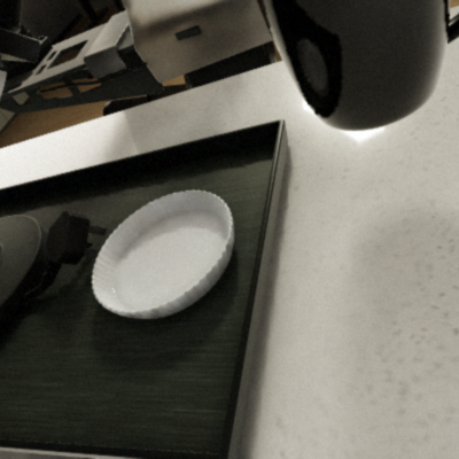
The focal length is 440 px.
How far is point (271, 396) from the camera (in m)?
0.209
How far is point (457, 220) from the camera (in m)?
0.235
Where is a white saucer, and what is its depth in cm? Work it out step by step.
Pixel: (153, 275)
Edges: (103, 306), (228, 206)
Size in pixels = sqrt((228 - 103)^2 + (306 - 206)^2) = 160 px
Real size ≈ 10.0 cm
Depth = focal length * real size / size in pixels = 440 * 10.0 / 160 = 27.5 cm
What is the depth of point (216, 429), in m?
0.203
